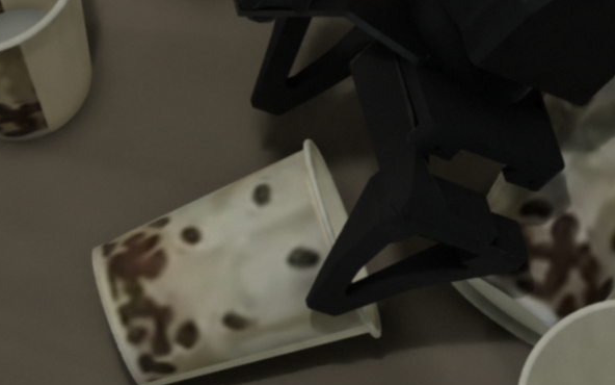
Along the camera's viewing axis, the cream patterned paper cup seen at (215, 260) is 4.7 ft out.
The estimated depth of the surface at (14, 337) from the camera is 4.9 ft.
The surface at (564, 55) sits 4.4 ft from the camera.
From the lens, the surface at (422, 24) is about 4.5 ft away.
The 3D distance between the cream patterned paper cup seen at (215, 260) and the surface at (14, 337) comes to 0.4 ft.
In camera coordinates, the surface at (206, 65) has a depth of 5.0 ft.
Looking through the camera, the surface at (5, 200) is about 5.0 ft away.
